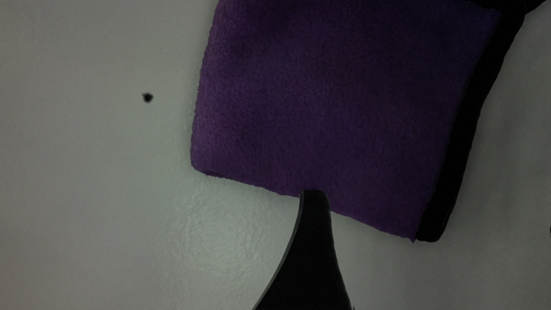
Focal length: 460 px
the point at column 13, row 129 left-right offset from the gripper axis ... 15 centimeters to the left
remaining stroke from fingertips to the point at column 13, row 129 ... 8 centimeters
TCP advance needed to reach the point at column 433, row 126 ... 6 centimeters
gripper lateral delta to the point at column 97, row 166 ... 12 centimeters to the left
gripper advance to level with the point at column 97, row 166 ... 8 centimeters
